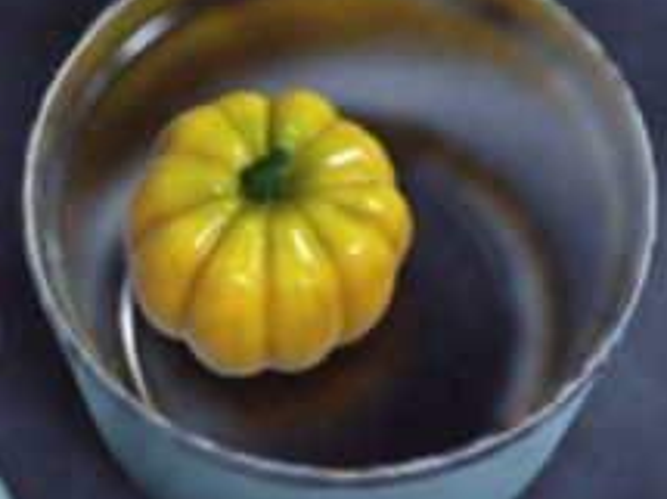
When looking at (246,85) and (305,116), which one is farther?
(246,85)

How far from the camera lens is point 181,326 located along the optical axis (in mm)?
396

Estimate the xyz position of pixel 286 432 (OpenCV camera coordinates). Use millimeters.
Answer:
(-14, 54, 411)

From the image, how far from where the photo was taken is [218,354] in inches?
15.30

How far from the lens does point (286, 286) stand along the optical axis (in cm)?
37.5

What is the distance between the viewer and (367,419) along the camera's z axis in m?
0.41

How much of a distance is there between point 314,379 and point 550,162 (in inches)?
3.69

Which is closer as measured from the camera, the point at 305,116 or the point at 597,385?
the point at 305,116

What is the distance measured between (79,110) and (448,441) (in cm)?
14.3

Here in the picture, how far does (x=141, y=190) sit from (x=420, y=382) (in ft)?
0.33

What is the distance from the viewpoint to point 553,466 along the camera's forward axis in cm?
41.3

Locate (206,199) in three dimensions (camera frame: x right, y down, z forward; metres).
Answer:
(-0.035, -0.014, 0.384)

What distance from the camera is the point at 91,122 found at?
378 mm

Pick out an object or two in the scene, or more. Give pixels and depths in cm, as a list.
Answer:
- yellow pumpkin [305,206]: 38.3 cm

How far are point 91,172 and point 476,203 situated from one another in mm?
126

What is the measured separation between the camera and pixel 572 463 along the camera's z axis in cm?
41.4

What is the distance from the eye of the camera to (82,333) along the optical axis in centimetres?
34.4
